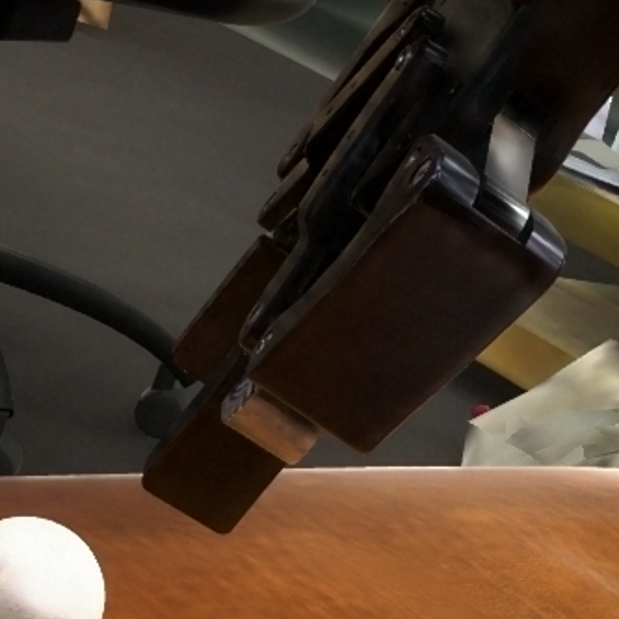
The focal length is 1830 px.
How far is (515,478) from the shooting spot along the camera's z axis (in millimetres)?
753

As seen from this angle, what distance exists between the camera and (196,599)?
50.3 centimetres

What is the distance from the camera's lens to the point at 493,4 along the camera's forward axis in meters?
0.344

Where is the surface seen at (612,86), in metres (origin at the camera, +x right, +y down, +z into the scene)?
(0.053, -0.039, 0.323)

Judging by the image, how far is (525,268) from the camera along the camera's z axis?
30.3cm

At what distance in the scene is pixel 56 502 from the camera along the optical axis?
55.1 centimetres

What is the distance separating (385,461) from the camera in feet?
7.183

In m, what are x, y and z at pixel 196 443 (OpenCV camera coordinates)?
(-0.023, 0.027, 0.363)

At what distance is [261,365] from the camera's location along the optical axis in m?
0.326

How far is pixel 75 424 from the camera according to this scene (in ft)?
6.301

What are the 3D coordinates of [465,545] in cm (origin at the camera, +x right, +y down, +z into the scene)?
(5.4, 8.1, 62.5)

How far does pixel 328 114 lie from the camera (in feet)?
1.278
